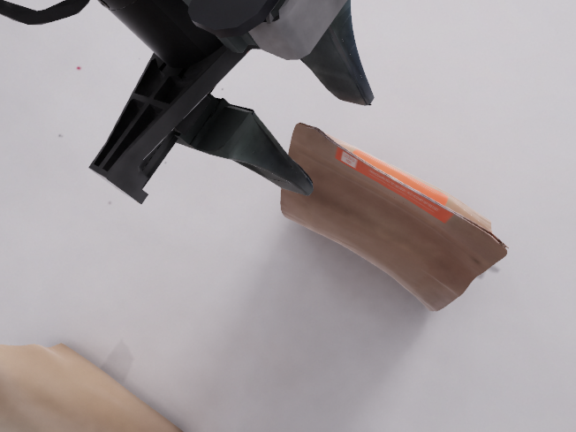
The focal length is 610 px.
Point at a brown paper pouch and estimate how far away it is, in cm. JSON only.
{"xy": [356, 198], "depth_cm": 33.8}
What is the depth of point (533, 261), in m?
0.437
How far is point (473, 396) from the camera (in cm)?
41.7
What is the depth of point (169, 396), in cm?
44.3
